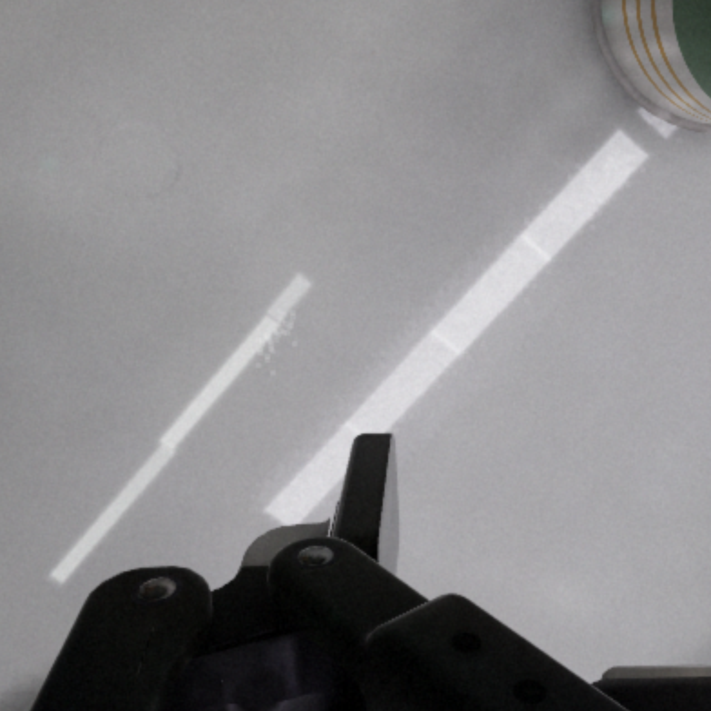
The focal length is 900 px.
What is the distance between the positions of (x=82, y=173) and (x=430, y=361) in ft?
0.439

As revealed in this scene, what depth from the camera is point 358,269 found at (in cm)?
30.8

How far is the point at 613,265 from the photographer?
0.299 metres

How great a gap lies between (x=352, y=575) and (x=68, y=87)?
234 mm

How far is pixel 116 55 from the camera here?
0.288m

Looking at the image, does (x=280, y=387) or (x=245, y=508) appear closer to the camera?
(x=280, y=387)

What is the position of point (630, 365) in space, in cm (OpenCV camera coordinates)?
(9.8, 0.4, 31.3)

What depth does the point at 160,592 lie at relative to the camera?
0.110m

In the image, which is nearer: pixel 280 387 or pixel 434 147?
pixel 434 147

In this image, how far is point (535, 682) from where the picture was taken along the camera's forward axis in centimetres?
8.3

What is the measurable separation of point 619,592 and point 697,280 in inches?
5.14

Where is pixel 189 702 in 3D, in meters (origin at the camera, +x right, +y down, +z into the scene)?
(-0.019, 0.041, 0.111)

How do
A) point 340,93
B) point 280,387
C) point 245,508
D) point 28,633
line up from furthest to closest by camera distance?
point 28,633
point 245,508
point 280,387
point 340,93

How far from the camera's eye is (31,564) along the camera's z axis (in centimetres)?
36.9

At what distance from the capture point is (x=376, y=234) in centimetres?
30.3

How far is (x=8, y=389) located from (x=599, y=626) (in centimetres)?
24.3

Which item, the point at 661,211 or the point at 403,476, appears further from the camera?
the point at 403,476

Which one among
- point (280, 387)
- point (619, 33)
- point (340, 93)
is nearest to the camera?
point (619, 33)

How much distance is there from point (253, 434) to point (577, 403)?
119 mm

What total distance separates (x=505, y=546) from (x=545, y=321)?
0.307 ft

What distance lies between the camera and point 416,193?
0.296 metres

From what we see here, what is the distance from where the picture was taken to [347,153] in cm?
29.3

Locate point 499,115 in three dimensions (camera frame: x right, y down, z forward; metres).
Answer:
(0.047, -0.078, 0.283)
